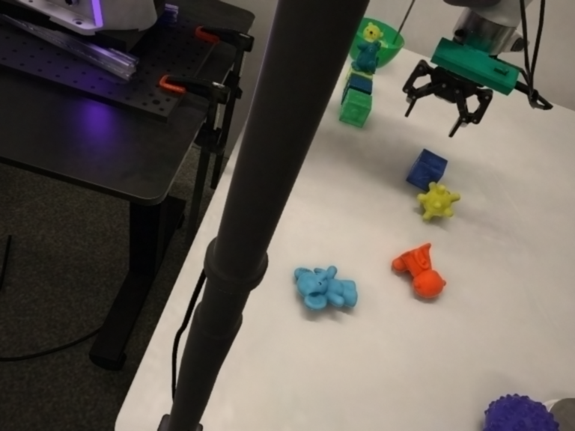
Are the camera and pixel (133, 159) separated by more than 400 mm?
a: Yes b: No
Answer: a
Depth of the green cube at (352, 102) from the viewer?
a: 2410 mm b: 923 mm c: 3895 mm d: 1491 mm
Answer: b
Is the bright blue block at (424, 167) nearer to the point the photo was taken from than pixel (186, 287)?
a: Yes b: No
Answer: b
